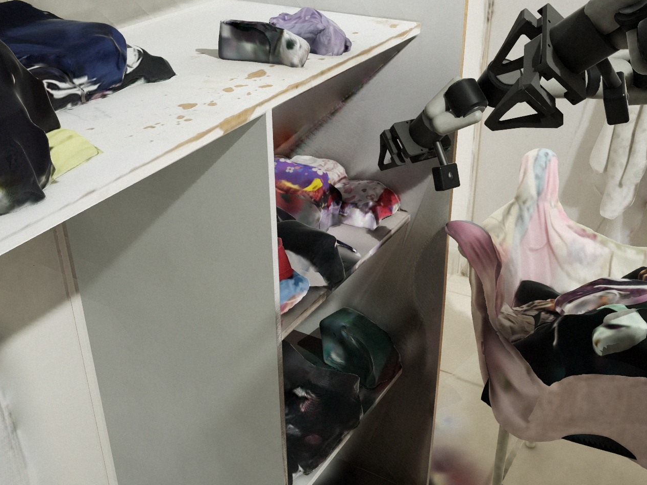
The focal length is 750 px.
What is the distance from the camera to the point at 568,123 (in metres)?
2.357

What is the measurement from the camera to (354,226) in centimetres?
152.3

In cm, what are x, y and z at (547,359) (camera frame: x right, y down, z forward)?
(44.8, 23.3, 150.4)

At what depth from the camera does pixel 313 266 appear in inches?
51.40

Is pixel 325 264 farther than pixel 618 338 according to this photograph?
No

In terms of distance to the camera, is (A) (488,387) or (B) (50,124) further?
(A) (488,387)

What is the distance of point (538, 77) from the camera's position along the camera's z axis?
751mm

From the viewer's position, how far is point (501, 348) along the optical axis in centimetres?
147.8

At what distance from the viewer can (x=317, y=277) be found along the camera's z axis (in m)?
1.308

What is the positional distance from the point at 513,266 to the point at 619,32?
1187 millimetres

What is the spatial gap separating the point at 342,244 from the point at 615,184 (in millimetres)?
1045

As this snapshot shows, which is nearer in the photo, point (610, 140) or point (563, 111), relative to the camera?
point (610, 140)

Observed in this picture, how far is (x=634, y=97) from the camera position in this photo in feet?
4.175

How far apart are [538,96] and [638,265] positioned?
1244 mm

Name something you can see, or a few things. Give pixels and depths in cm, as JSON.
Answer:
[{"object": "small grey folded garment", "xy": [266, 46], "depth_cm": 113.0}, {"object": "dark green garment", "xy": [355, 354], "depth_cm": 169.7}]

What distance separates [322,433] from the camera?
5.114ft

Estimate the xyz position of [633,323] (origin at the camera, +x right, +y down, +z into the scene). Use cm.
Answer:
(59.0, 15.3, 143.5)

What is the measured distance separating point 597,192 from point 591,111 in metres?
0.251
